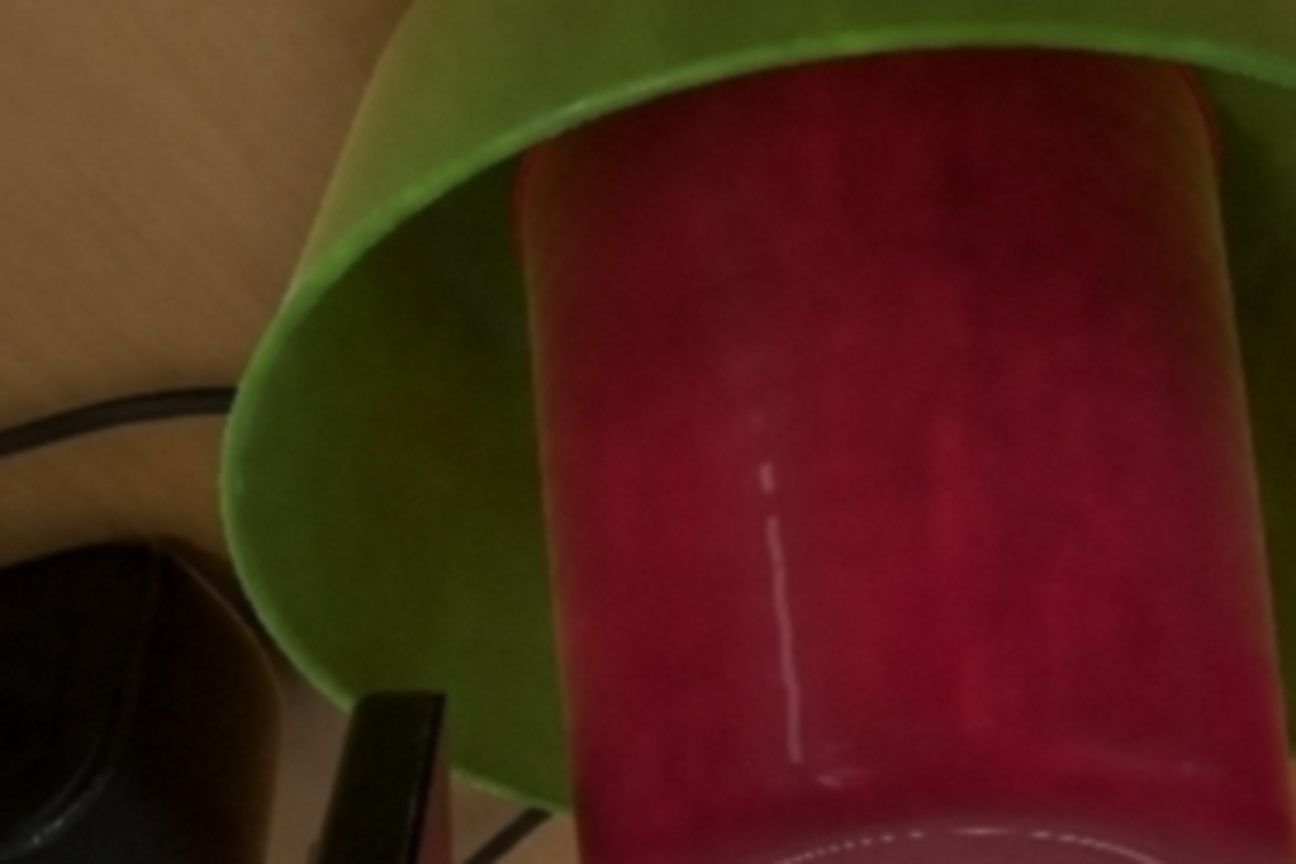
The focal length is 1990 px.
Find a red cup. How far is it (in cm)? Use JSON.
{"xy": [827, 813], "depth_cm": 14.0}
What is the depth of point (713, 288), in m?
0.165
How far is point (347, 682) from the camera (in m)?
0.195
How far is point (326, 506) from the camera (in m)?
0.195
